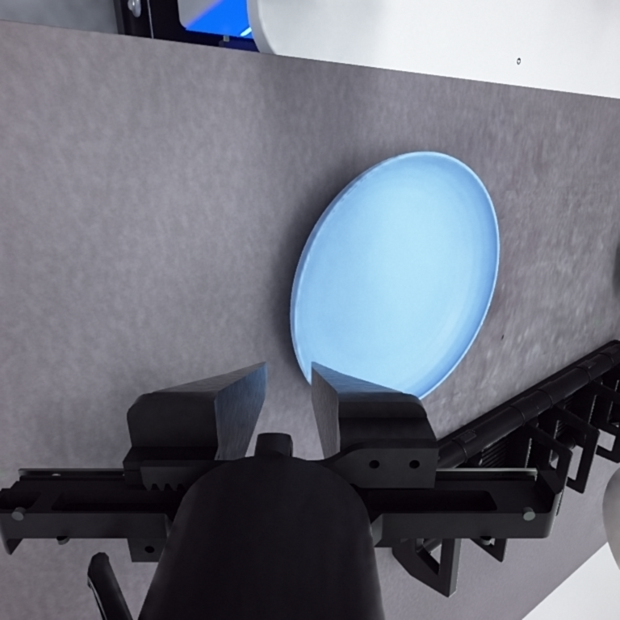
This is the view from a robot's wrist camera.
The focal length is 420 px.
What's the camera depth reading for the spot at pixel [260, 337]? [inches]
Answer: About 11.5 inches
in the picture how much farther away the spot at pixel [59, 110] is than the spot at pixel [144, 609]
[inches]
Answer: About 4.2 inches
Is the blue plate @ [394, 311] more than 9 inches from where the picture was taken? (yes/no)
Answer: Yes
Hey, which is nearer the camera, the spot at pixel [276, 497] or the spot at pixel [106, 332]?
Answer: The spot at pixel [276, 497]
quick q: the spot at pixel [543, 81] under 5.9 inches from the cam? (yes/no)
Answer: No
Tell me the distance between the camera and the spot at pixel [542, 368]. [inches]
Answer: About 20.9 inches
How far is the spot at pixel [59, 110] to the spot at pixel [144, 609]? [inches]
Answer: About 8.1 inches
